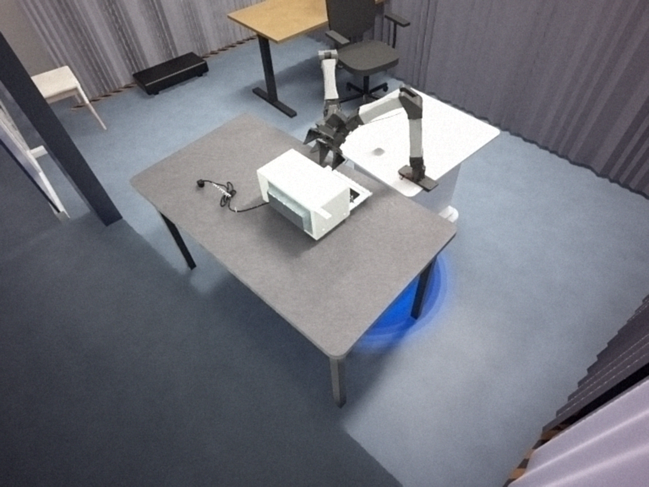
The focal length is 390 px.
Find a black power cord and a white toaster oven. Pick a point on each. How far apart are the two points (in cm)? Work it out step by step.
Black power cord: at (201, 182), depth ≈ 188.0 cm
White toaster oven: at (312, 210), depth ≈ 150.6 cm
Offset across the image ≈ 57.1 cm
Depth offset = 188.0 − 150.6 = 37.4 cm
Straight-line distance = √(offset across the image² + depth offset²) = √(57.1² + 37.4²) = 68.3 cm
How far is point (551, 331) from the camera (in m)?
2.15
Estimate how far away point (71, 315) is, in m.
2.38
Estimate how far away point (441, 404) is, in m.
1.94
